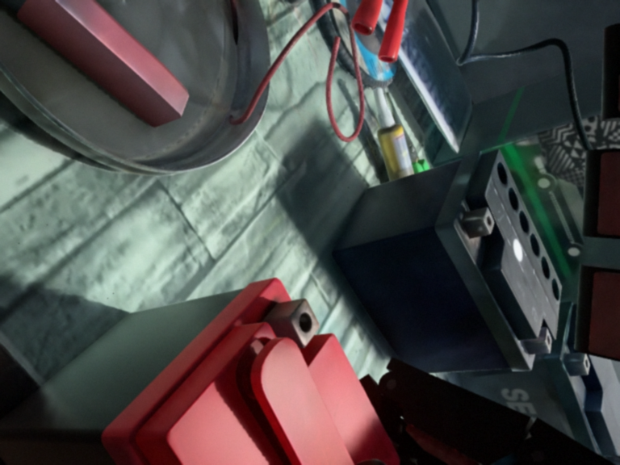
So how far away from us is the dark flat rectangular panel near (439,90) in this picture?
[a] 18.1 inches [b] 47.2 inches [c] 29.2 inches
a
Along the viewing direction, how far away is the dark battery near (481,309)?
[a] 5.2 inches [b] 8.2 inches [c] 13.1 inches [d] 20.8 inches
c
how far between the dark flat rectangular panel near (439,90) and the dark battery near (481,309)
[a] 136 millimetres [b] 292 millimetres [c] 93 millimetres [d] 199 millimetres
d
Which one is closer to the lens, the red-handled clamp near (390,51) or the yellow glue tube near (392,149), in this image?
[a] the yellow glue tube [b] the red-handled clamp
b
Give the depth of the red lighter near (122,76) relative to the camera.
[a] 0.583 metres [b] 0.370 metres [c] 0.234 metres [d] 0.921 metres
c
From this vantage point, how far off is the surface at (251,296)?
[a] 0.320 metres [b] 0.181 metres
b
